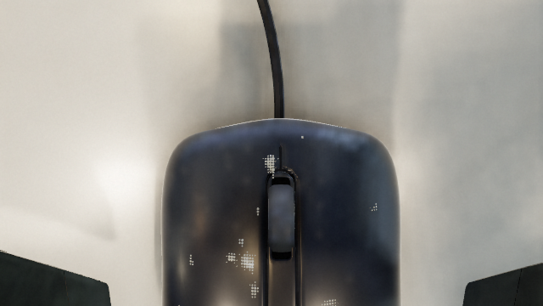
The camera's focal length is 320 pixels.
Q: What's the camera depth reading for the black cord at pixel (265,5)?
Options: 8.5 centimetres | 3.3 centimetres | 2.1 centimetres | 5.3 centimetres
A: 8.5 centimetres
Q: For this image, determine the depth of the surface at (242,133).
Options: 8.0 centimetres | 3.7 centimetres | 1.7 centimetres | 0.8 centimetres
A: 8.0 centimetres
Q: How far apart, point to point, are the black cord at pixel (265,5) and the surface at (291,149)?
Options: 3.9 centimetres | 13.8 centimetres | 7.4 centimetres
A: 3.9 centimetres
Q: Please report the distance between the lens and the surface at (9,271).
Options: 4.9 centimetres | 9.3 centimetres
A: 4.9 centimetres
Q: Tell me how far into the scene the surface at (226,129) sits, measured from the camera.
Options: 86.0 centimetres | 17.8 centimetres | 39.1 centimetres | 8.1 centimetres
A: 8.1 centimetres
